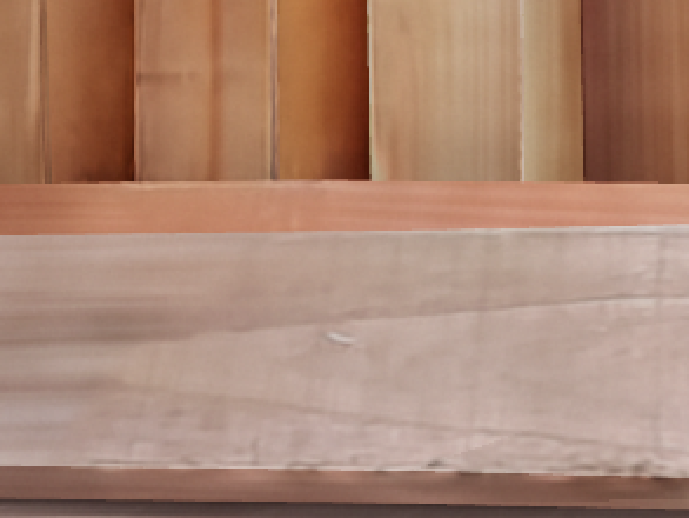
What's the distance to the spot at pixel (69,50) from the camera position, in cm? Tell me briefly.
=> 85.9 centimetres, roughly.
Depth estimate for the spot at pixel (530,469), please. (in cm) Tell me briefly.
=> The camera is 67.2 centimetres from the spot at pixel (530,469).
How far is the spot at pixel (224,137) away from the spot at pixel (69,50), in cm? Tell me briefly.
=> It comes to 8.1 centimetres.
